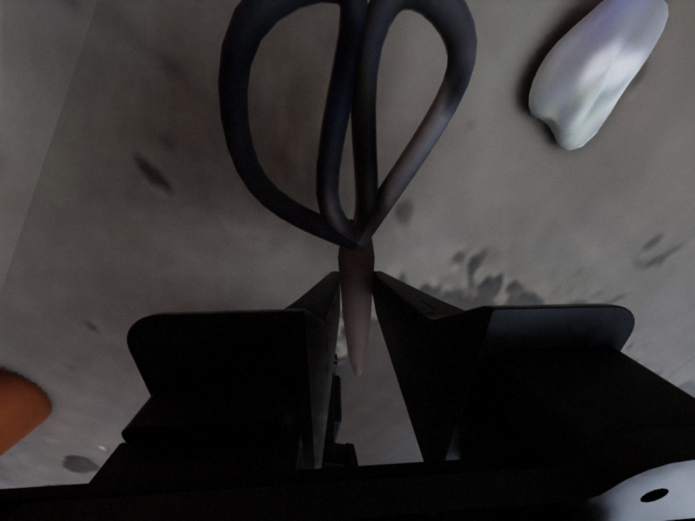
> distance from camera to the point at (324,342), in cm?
5.8 cm
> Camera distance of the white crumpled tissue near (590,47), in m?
0.114 m
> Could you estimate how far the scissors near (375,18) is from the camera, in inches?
2.8 in
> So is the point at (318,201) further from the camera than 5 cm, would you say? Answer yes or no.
yes
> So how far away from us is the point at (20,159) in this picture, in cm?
13.4 cm
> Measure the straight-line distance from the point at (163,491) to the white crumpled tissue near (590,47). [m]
0.226 m
